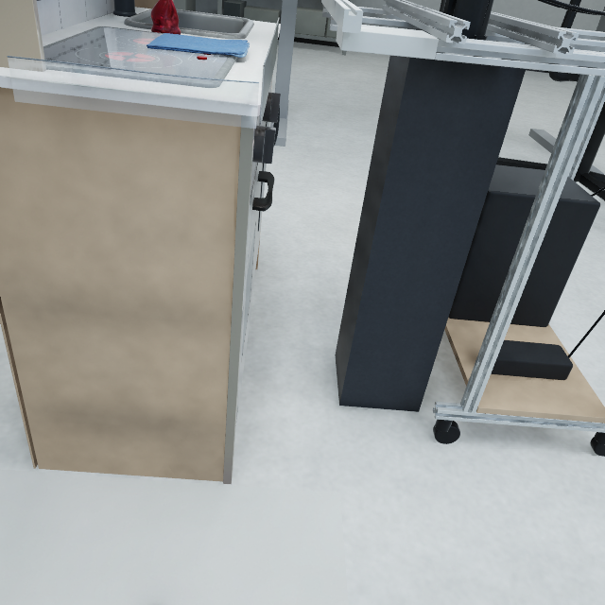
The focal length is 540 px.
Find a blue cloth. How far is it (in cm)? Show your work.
Pixel: (207, 45)
Edge pixels: (152, 40), (247, 49)
Size in pixels = sqrt((247 - 152)**2 + (49 - 40)**2) = 95 px
True size ~ 11.5 cm
Distance from the camera = focal length * true size / size in pixels = 540 * 11.5 / 95 = 65.4 cm
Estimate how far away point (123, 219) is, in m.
0.559
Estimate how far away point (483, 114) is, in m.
0.674
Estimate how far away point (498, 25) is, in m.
0.707
